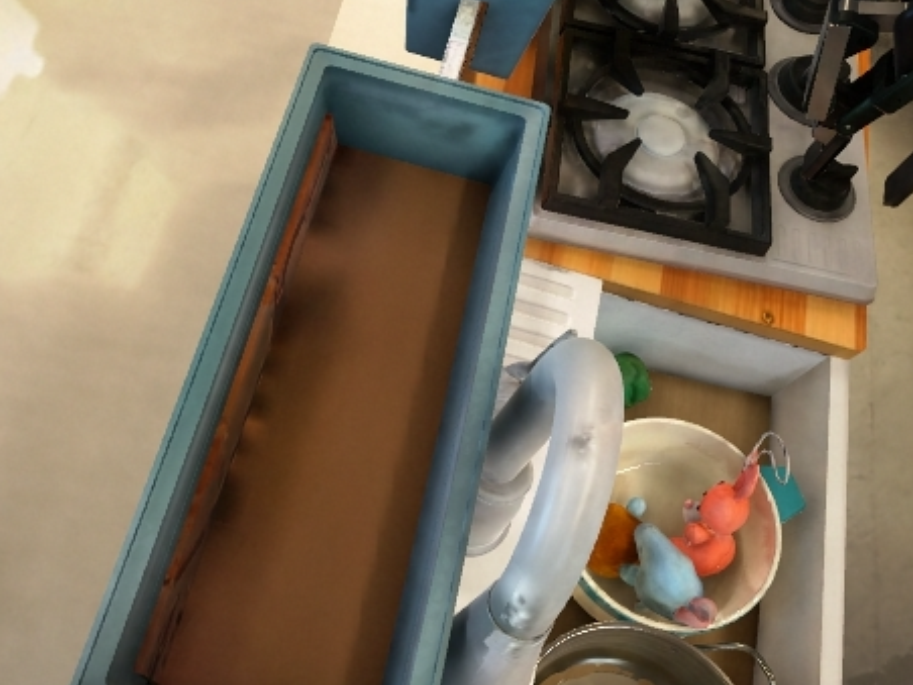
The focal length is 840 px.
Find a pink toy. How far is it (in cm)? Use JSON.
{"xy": [714, 512], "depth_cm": 47.9}
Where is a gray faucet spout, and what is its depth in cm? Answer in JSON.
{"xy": [566, 378], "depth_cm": 24.2}
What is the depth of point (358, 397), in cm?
32.4
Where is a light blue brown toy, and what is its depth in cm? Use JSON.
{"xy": [681, 599], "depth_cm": 46.1}
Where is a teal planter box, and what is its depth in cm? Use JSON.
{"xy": [245, 591], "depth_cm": 29.0}
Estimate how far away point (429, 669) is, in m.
0.246
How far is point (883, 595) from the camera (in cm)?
105.0
